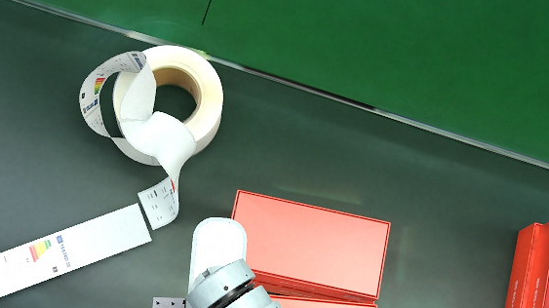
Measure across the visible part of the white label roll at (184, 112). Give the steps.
Real span ≈ 15.1 cm
Opposite edges: (122, 151), (222, 89)
Span in the image = sqrt((222 - 122)^2 + (151 - 89)^2) = 118 px
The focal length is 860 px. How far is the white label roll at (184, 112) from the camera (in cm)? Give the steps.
Depth = focal length * real span / span in the image = 860 * 15.1 / 118 = 110.1 cm
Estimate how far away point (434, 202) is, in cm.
112.5
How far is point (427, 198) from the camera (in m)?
1.126
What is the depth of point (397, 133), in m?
1.149
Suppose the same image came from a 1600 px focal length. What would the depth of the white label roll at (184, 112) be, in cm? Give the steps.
Depth = focal length * real span / span in the image = 1600 * 15.1 / 118 = 204.7 cm
